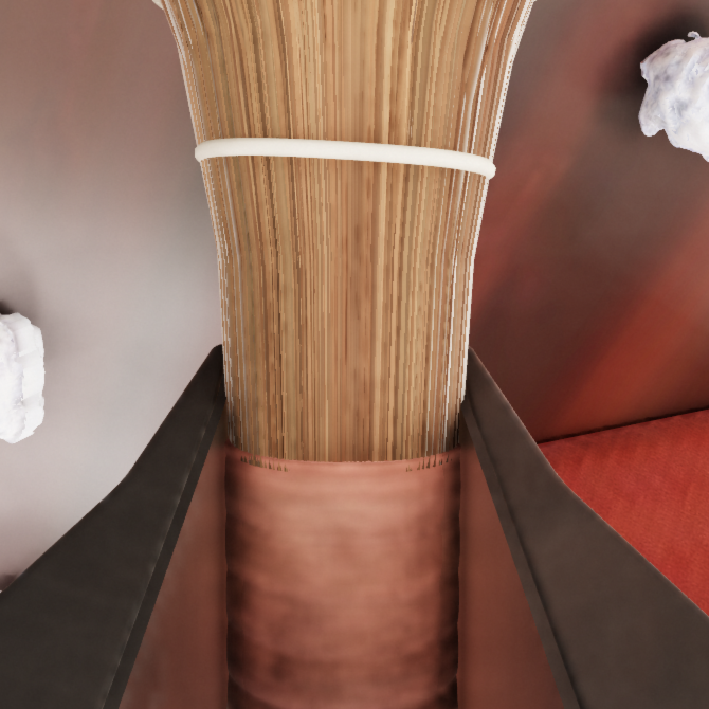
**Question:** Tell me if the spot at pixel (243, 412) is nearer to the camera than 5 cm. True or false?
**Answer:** false

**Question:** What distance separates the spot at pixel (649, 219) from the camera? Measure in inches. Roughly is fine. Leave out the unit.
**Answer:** 15

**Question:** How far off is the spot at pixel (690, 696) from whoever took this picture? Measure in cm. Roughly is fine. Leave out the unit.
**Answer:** 6

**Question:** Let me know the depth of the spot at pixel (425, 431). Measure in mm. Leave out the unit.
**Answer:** 90

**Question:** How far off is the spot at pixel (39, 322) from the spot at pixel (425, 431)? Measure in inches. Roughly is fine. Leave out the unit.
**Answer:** 11

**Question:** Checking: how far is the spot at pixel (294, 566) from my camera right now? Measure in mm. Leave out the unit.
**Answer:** 90

